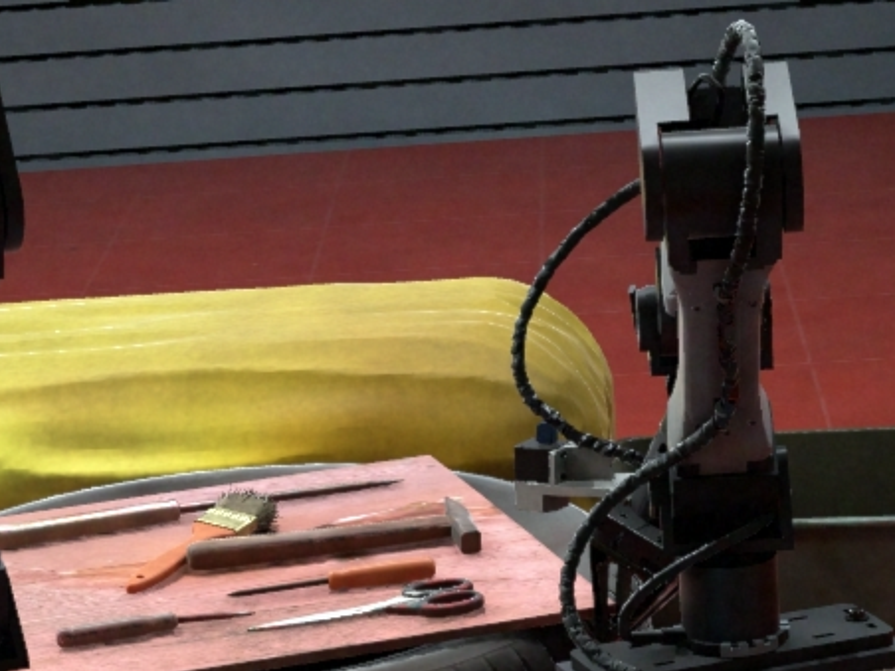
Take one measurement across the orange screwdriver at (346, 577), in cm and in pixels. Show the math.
True size ≈ 14.5 cm
Opposite edges: (231, 592), (435, 566)
Size in the image = √((435 − 231)² + (592 − 566)²) = 206 px
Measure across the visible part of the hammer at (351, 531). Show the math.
True size ≈ 20.1 cm
Opposite edges: (198, 541), (474, 524)
Size in the image = √((474 − 198)² + (541 − 524)²) = 277 px
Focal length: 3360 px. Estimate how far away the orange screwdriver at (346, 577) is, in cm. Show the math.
Distance from the camera = focal length × true size ÷ size in the image = 3360 × 14.5 ÷ 206 = 236.5 cm
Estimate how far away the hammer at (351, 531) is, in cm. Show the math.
Distance from the camera = focal length × true size ÷ size in the image = 3360 × 20.1 ÷ 277 = 243.8 cm
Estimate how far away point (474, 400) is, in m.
2.82
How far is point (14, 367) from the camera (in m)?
2.92
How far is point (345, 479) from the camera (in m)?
2.65
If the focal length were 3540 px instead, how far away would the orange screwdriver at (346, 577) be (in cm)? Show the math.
Distance from the camera = focal length × true size ÷ size in the image = 3540 × 14.5 ÷ 206 = 249.2 cm
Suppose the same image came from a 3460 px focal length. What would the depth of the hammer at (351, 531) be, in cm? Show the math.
Distance from the camera = focal length × true size ÷ size in the image = 3460 × 20.1 ÷ 277 = 251.1 cm
